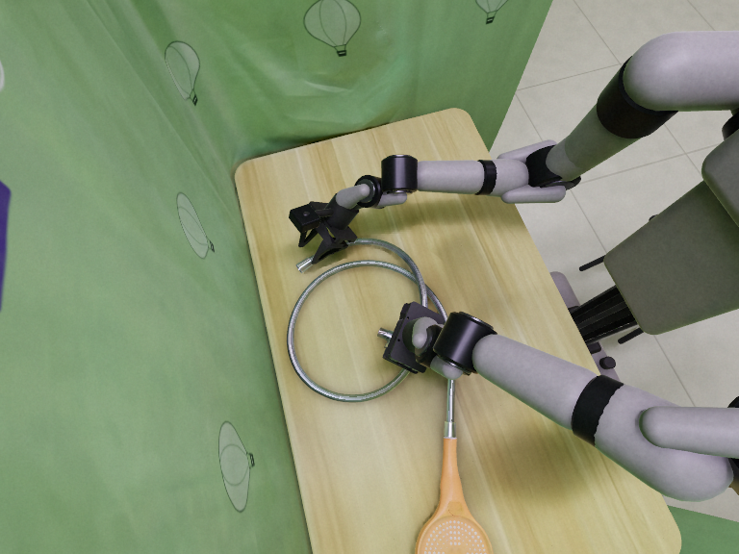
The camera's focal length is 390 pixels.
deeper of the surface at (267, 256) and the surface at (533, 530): the surface at (267, 256)
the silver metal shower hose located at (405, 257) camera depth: 81.7 cm
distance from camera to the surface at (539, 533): 67.1 cm
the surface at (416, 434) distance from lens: 73.2 cm
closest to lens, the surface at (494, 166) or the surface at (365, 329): the surface at (494, 166)
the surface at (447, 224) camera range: 88.9 cm
